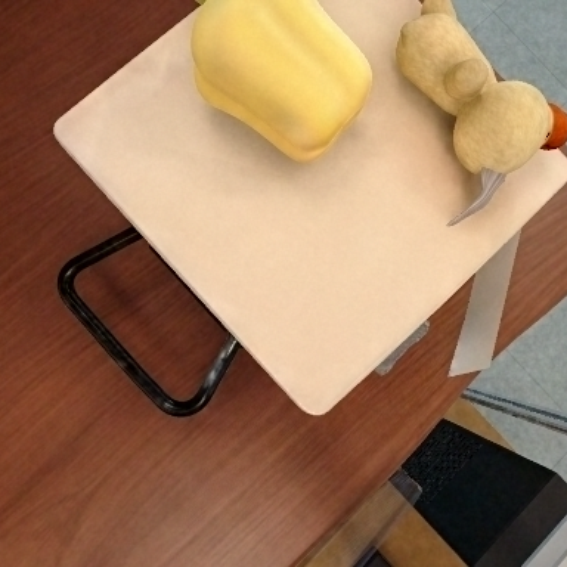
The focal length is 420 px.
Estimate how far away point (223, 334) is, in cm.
25.8
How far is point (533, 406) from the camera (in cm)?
58.0
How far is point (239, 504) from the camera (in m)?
0.250
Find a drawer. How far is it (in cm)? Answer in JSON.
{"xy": [121, 353], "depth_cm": 21.6}
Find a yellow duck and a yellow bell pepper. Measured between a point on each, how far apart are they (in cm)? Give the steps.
Yellow duck: at (449, 74), depth ~ 14.6 cm
Yellow bell pepper: at (290, 73), depth ~ 12.8 cm
Difference in the image plane ~ 5.7 cm
Depth difference = 14.6 - 12.8 = 1.8 cm
Distance = sqrt(difference in the image plane**2 + depth difference**2) = sqrt(5.7**2 + 1.8**2) = 6.0 cm
